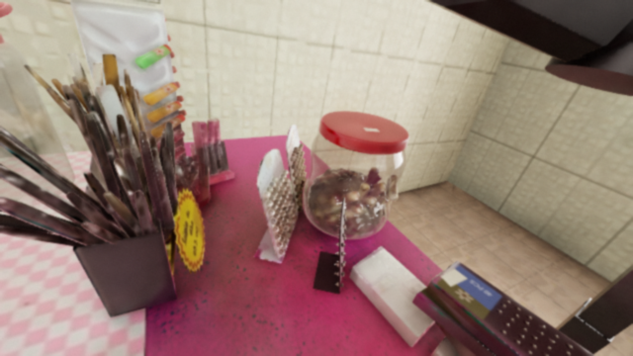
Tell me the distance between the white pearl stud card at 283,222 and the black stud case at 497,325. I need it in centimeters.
They're about 23.8 centimetres apart.
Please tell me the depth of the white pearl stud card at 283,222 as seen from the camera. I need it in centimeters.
33.7 centimetres or so.
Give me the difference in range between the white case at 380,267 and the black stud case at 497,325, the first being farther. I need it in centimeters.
12.0 centimetres behind.
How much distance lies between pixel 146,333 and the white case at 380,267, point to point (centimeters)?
They're about 25.0 centimetres apart.
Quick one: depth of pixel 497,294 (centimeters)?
21.5 centimetres, roughly.
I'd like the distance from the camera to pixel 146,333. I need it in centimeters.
23.5 centimetres from the camera.
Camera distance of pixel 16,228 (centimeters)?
Pixel 16,228 sits about 15.2 centimetres away.
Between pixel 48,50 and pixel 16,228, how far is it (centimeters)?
roughly 115.6 centimetres
